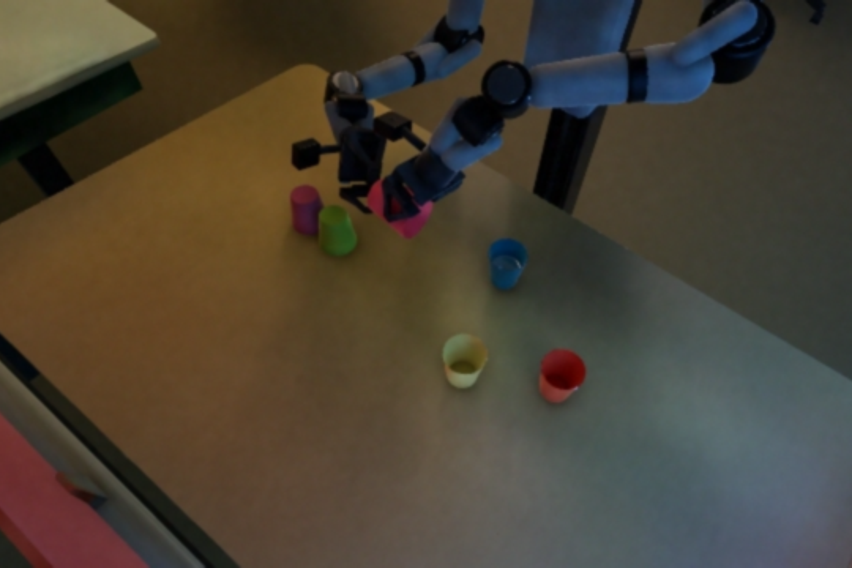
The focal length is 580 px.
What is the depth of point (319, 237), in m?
1.155
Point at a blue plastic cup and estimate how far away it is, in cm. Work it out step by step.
Pixel: (510, 250)
Edge pixels: (493, 283), (515, 240)
Span in pixels = sqrt((515 - 493)**2 + (283 - 240)**2) = 48 px
Actual span ~ 9.5 cm
Distance = focal length * actual span / span in pixels = 580 * 9.5 / 48 = 114.8 cm
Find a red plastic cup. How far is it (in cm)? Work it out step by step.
Pixel: (557, 377)
Edge pixels: (541, 391), (577, 355)
Span in pixels = sqrt((577 - 541)**2 + (391 - 355)**2) = 51 px
Actual span ~ 8.8 cm
Distance = focal length * actual span / span in pixels = 580 * 8.8 / 51 = 100.1 cm
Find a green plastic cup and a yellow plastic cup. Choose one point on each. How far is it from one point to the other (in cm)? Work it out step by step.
Green plastic cup: at (332, 231), depth ~ 111.3 cm
Yellow plastic cup: at (474, 355), depth ~ 103.1 cm
Offset across the image ~ 35.6 cm
Depth offset = 111.3 - 103.1 = 8.2 cm
Total distance = sqrt(offset across the image**2 + depth offset**2) = sqrt(35.6**2 + 8.2**2) = 36.5 cm
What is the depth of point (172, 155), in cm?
127.8
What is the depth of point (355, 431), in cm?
97.2
